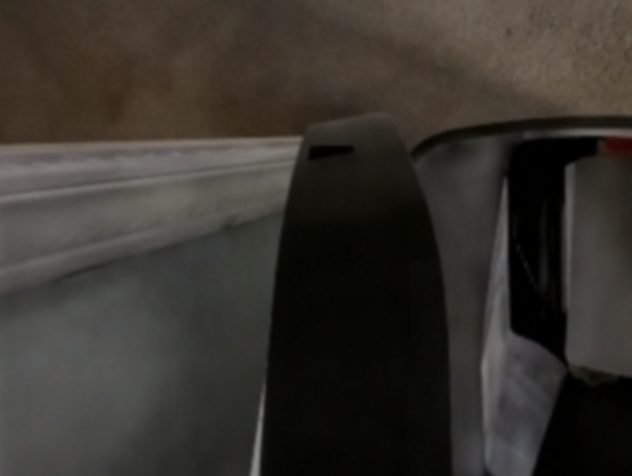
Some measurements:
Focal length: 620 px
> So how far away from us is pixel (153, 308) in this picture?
45.3 centimeters or so.
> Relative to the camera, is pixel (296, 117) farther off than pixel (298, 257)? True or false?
true
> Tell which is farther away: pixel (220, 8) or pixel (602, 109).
I'd go with pixel (220, 8).
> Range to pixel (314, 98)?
Maybe 95.9 centimeters.
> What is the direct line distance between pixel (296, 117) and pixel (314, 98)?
Roughly 4.1 centimeters.
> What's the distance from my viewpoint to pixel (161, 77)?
Its depth is about 104.6 centimeters.
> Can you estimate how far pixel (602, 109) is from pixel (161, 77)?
Roughly 69.3 centimeters.
